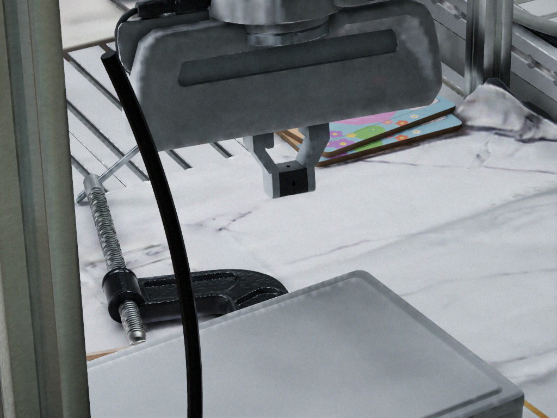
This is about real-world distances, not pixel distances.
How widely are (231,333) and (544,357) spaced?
40.7 cm

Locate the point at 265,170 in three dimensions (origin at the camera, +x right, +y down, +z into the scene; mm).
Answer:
(-8, -24, 1408)

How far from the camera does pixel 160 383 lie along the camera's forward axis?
4.173 ft

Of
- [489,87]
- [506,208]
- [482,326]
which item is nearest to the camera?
[482,326]

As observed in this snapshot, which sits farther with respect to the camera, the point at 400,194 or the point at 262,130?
the point at 400,194

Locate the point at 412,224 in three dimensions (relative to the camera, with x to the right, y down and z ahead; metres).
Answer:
(0.108, 0.013, 1.831)

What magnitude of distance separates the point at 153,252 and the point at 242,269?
7.7 centimetres

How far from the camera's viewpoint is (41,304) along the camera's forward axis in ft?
2.615

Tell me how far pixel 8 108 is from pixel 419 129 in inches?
48.95

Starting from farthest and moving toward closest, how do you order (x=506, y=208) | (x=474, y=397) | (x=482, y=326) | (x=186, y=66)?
1. (x=506, y=208)
2. (x=482, y=326)
3. (x=186, y=66)
4. (x=474, y=397)

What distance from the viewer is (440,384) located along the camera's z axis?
126.7 centimetres

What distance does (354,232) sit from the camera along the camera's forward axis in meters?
1.821

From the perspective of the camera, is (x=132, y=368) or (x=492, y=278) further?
(x=492, y=278)

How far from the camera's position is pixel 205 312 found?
1711 millimetres

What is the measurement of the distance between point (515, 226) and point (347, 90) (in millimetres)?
465

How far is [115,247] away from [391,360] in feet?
1.690

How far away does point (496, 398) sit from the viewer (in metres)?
1.257

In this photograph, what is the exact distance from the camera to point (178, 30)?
1.348 m

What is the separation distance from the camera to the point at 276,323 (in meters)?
1.326

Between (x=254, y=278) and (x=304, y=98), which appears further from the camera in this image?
(x=254, y=278)

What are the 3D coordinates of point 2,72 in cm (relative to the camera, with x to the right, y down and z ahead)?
(-9.0, -4.4, 73.3)

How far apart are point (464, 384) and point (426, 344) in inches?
1.81

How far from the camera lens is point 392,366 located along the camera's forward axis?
128.4 cm
